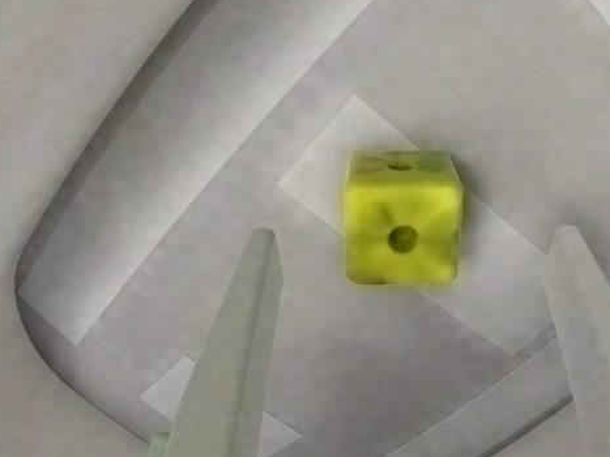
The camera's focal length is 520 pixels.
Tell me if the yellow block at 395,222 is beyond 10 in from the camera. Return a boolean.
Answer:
False
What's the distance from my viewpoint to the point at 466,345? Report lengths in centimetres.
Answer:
20.8 cm.
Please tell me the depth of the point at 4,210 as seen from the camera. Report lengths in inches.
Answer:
I'd estimate 6.4 in.
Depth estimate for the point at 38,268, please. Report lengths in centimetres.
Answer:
It's about 22.0 cm away.
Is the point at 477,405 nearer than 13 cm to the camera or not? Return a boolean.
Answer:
False
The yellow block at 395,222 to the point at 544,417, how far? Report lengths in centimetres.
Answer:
My estimate is 15.2 cm.
